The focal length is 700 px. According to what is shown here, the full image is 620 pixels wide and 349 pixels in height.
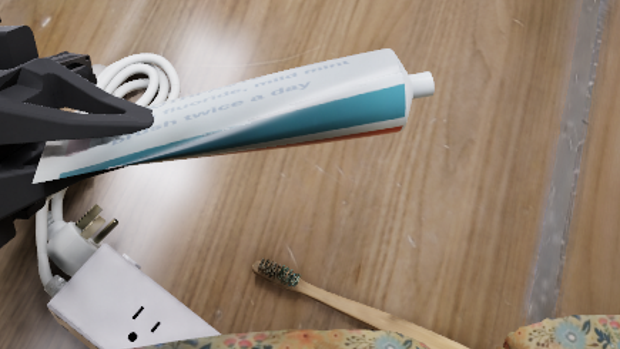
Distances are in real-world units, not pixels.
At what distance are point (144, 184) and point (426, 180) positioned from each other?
0.20 metres

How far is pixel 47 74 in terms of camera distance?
1.040 ft

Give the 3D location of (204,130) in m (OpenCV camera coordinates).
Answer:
(-0.043, -0.018, 0.285)

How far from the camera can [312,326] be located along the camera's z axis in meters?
0.47

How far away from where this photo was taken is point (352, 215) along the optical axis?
19.69 inches

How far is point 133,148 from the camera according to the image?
283 mm

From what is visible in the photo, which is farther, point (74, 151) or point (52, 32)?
point (52, 32)

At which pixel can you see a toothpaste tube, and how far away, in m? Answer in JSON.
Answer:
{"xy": [364, 108], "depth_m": 0.294}

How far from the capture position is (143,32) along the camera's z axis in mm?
517

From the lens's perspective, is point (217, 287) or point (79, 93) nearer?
point (79, 93)

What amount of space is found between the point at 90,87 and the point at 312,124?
0.346ft

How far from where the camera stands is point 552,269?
519 millimetres

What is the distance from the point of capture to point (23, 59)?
12.74 inches

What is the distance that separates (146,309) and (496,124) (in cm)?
31.1

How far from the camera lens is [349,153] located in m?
0.52

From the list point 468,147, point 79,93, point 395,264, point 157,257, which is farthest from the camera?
point 468,147

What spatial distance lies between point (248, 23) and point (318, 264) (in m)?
0.20

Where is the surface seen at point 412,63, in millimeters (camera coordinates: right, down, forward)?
(81, -88, 559)
